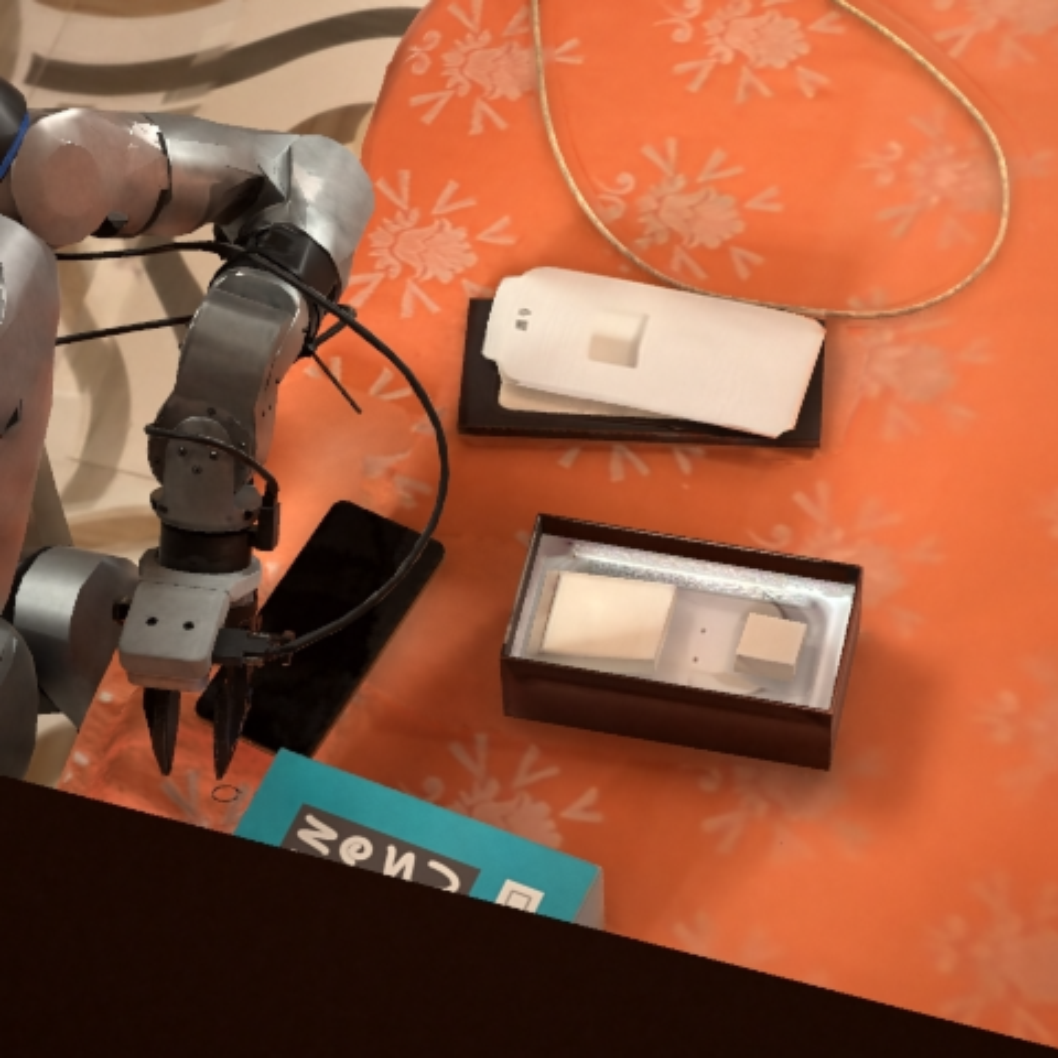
0.08 m of clearance, enough for the small cream block @ (765, 646)?
(a) Yes
(b) No
=> a
Tell me the distance from the viewpoint to the small cream block @ (765, 646).
(a) 1.1 m
(b) 2.3 m
=> b
what is distance of the cream rectangular block @ (576, 624) to the camera
(a) 3.6 m
(b) 2.3 m
(c) 1.5 m
=> b
For the log: distance between the open phone box @ (560, 704) and the cream card sheet @ (519, 393)?
(a) 0.4 m
(b) 0.2 m
(c) 0.8 m
(d) 1.4 m
=> b
What distance is the white phone packaging @ (576, 325) from the camera at?
(a) 2.5 m
(b) 1.2 m
(c) 0.6 m
(d) 0.3 m
=> a
